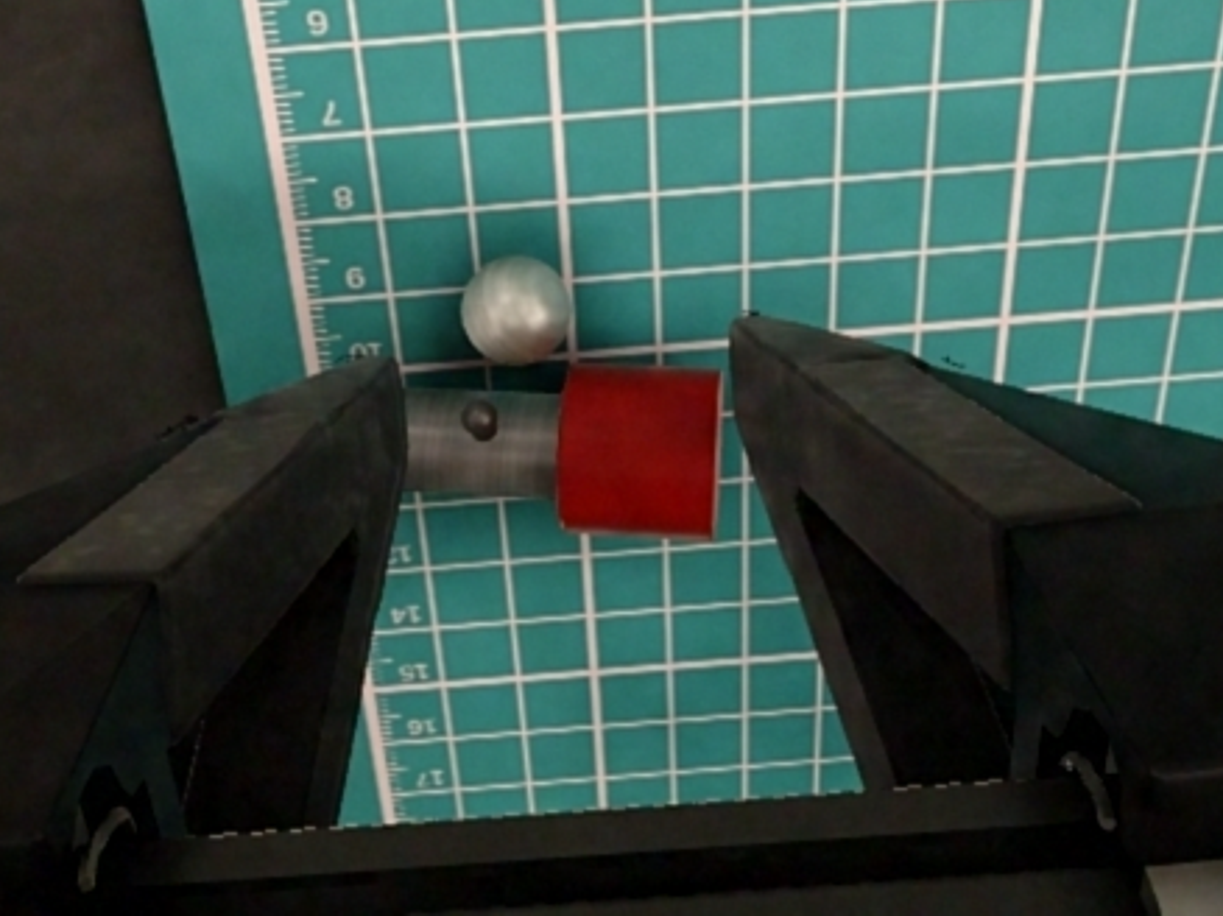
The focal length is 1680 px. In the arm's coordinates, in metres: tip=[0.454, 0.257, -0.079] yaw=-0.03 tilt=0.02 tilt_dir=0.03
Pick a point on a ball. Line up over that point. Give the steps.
Ball: pixel (517, 305)
Going straight down, the gripper lands at: (548, 291)
Error right in the picture ≈ -0.004 m
Error up in the picture ≈ 0.000 m
Picture right, in the arm's axes = (cos(yaw), sin(yaw)) = (cos(-0.03), sin(-0.03)) = (1.000, -0.030)
Picture up, in the arm's axes = (-sin(yaw), cos(yaw)) = (0.030, 1.000)
Move = error right × picture right + error up × picture up = -0.004 × (1.000, -0.030) + 0.000 × (0.030, 1.000) = (-0.004, 0.000) m
Target = tip + move = (0.454, 0.257) + (-0.004, 0.000) = (0.450, 0.257) m
Length of the move = √((-0.004)² + 0.000²) = 0.004 m
Lined up before moving (within 0.02 m)? 0.004 < 0.02, so yes
